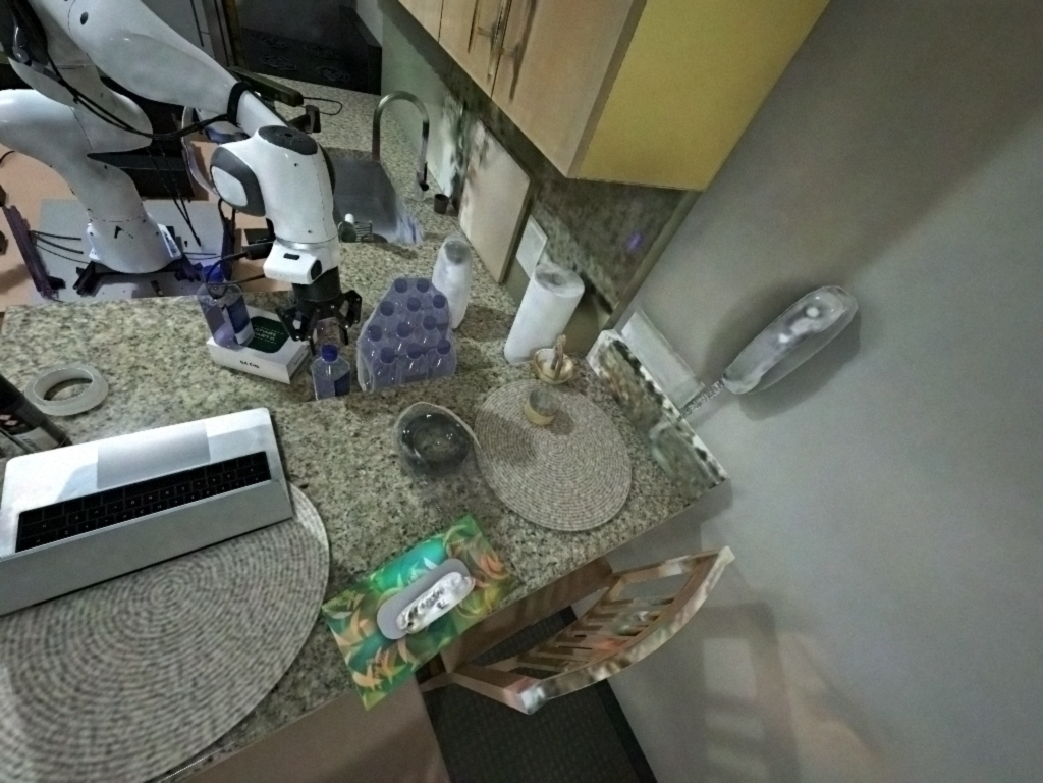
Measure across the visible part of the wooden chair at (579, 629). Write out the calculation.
Physical size ~ 52.0 cm
Edge pixels: (470, 689), (730, 548)
Size in pixels = sqrt((730 - 470)**2 + (689 - 548)**2) = 296 px
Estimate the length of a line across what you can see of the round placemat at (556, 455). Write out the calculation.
Physical size ~ 36.8 cm
Edge pixels: (525, 380), (587, 530)
Size in pixels = sqrt((587 - 525)**2 + (530 - 380)**2) = 162 px
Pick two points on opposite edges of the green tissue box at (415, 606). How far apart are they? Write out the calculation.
Physical size ~ 12.9 cm
Edge pixels: (388, 564), (442, 649)
Size in pixels = sqrt((442 - 388)**2 + (649 - 564)**2) = 101 px
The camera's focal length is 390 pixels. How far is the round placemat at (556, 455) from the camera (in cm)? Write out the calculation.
Depth = focal length * physical size / size in pixels = 390 * 36.8 / 162 = 88.6 cm
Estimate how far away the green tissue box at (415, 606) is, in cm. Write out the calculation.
Depth = focal length * physical size / size in pixels = 390 * 12.9 / 101 = 49.8 cm
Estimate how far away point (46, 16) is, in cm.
54.4
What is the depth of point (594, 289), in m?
0.998
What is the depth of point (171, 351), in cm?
85.1
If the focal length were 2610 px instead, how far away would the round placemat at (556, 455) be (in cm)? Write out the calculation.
Depth = focal length * physical size / size in pixels = 2610 * 36.8 / 162 = 592.9 cm
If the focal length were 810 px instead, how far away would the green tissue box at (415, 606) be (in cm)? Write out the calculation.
Depth = focal length * physical size / size in pixels = 810 * 12.9 / 101 = 103.5 cm
